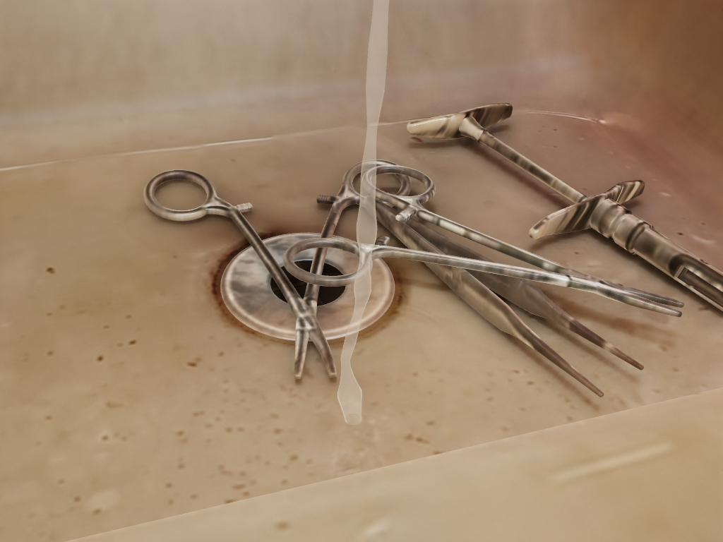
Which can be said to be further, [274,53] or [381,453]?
[274,53]

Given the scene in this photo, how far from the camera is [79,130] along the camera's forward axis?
0.357 metres

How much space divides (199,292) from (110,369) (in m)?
0.042

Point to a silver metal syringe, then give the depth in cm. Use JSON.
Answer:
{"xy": [635, 232], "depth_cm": 30.4}

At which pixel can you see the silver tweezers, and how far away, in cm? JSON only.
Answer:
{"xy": [530, 301], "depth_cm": 27.9}

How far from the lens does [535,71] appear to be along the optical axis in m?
0.416

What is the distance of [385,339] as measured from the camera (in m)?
0.270

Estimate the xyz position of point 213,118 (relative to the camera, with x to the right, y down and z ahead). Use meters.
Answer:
(-0.064, -0.066, 0.372)

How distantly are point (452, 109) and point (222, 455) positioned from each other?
0.727 feet

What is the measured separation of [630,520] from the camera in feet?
0.331

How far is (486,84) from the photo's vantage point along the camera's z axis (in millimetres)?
408

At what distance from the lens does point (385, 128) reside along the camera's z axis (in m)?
0.380

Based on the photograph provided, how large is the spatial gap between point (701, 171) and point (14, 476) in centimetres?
28.0

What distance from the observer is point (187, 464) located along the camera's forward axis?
0.228m

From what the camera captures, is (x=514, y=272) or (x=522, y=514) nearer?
(x=522, y=514)

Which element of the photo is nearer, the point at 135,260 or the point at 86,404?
the point at 86,404

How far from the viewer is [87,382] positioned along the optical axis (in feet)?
0.818

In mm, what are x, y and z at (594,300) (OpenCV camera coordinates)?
(78, 10, 290)

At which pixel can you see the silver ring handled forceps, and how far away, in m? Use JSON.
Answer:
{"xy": [608, 287], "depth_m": 0.272}

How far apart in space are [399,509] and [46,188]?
10.52 inches
